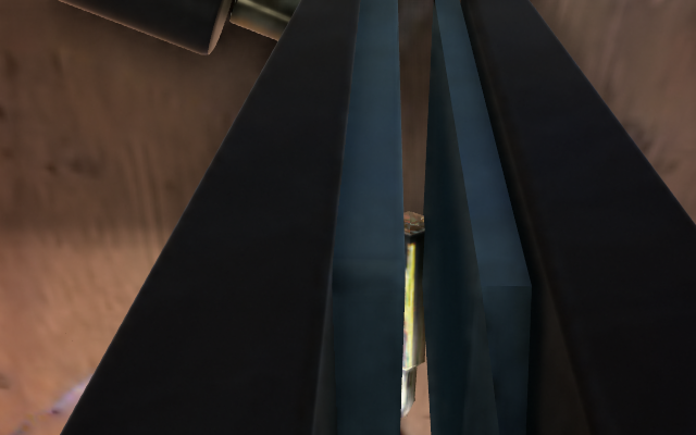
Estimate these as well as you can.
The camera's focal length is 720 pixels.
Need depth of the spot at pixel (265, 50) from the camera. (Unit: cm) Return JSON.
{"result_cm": 7.4}
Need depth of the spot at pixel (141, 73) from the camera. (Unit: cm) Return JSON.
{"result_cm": 7.6}
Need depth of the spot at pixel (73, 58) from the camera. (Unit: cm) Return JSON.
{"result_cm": 7.5}
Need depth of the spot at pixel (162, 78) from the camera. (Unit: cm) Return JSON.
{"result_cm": 7.6}
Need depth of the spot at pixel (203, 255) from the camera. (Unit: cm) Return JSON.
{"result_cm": 2.9}
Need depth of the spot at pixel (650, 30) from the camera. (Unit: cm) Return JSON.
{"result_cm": 7.1}
